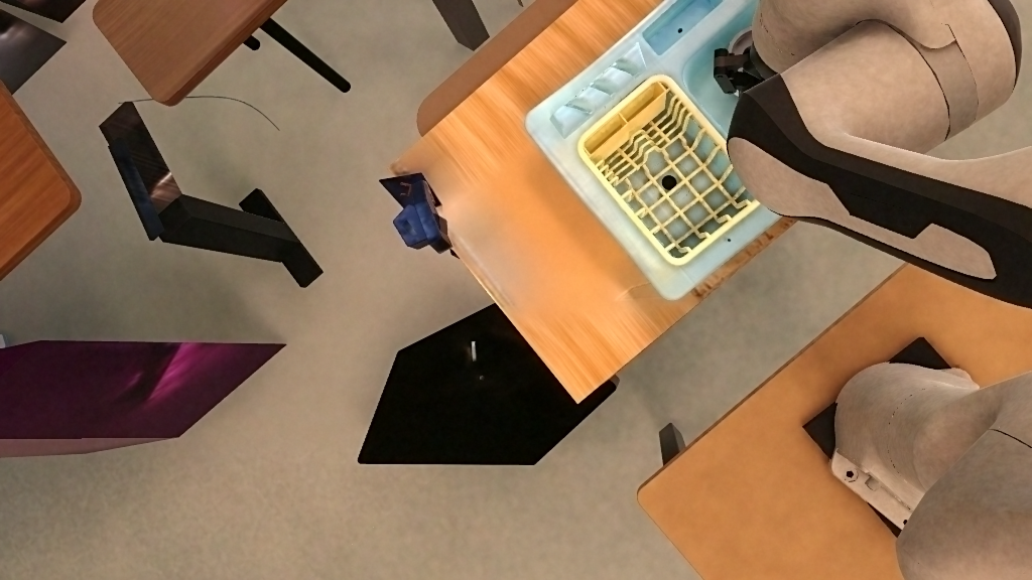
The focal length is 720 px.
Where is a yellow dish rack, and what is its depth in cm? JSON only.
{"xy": [621, 123], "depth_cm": 82.7}
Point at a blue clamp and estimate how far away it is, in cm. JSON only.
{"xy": [431, 229], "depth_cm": 84.9}
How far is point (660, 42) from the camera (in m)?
0.841
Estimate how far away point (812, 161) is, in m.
0.417
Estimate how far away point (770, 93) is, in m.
0.455
